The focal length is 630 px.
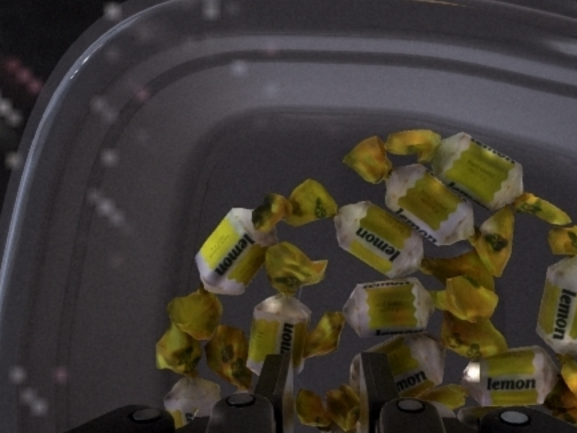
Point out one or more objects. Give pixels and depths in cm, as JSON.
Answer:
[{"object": "sweet", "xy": [268, 329], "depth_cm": 17.4}]

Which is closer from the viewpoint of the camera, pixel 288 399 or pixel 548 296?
pixel 288 399

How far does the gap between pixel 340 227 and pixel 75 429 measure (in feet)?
0.284

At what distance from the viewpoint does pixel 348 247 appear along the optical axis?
0.560 ft

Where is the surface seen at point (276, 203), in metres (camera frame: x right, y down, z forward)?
(-0.003, -0.003, 0.164)

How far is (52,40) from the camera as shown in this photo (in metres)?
0.189

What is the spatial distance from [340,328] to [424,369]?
0.025 meters

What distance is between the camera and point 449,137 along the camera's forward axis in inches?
6.63

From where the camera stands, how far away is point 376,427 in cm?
12.7

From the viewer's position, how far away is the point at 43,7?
18.8 cm

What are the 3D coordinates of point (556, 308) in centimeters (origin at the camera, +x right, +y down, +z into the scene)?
(7.1, 2.4, 16.4)

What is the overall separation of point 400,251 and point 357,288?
0.016m

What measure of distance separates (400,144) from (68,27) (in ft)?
0.341

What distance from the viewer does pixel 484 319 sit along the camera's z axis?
0.524 ft

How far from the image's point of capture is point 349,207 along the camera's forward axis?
0.172 meters

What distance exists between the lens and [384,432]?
11.3 cm

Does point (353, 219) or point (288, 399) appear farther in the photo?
point (353, 219)
